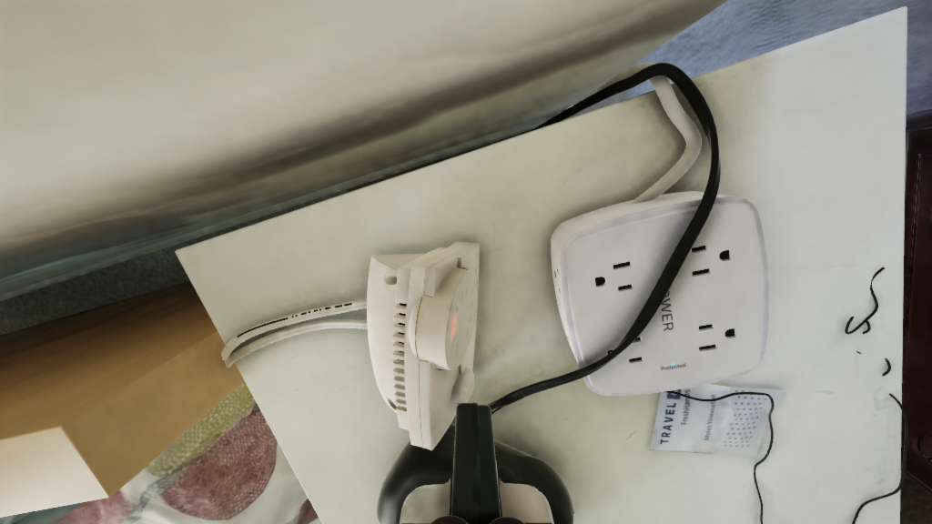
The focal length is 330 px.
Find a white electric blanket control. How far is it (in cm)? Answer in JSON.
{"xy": [423, 315], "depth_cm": 15.5}
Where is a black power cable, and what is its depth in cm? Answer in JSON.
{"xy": [686, 238], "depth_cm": 16.0}
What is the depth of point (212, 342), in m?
0.275
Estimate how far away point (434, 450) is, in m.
0.228
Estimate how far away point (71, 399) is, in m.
0.218
